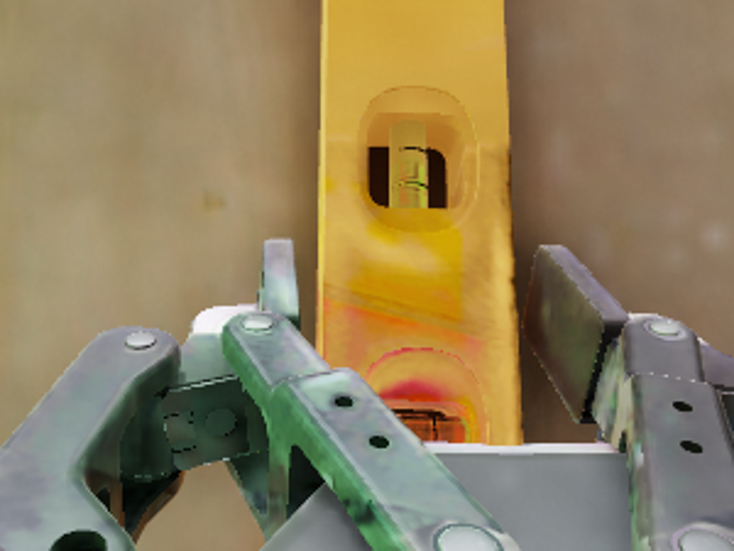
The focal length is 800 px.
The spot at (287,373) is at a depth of 11.4cm.
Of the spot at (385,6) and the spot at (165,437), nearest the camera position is the spot at (165,437).
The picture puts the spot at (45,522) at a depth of 8.4cm.
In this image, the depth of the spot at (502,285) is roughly 17.3cm.
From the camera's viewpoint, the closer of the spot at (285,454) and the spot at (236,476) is the spot at (285,454).
